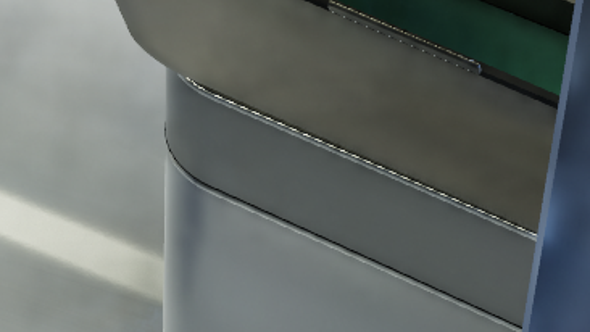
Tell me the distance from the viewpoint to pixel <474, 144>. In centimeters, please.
71.3 centimeters.
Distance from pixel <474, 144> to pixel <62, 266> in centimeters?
35.1 centimeters.
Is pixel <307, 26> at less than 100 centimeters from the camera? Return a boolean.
True
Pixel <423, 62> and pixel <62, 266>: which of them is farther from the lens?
Pixel <62, 266>.
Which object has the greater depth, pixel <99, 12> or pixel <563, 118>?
Pixel <99, 12>.
